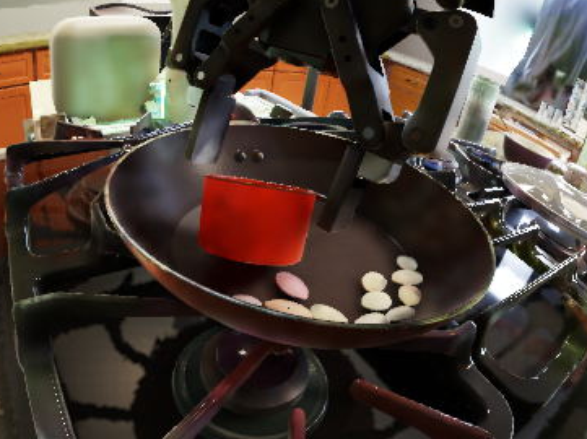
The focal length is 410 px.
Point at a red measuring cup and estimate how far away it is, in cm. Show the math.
Position in the image: (226, 210)
Endpoints: (200, 213), (307, 230)
Size in pixels = √((307 − 200)² + (230 − 213)²) = 108 px
True size ≈ 4.8 cm
Depth = focal length × true size / size in pixels = 410 × 4.8 / 108 = 18.2 cm
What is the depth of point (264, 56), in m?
0.177
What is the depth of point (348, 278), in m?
0.208
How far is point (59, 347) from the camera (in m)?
0.225
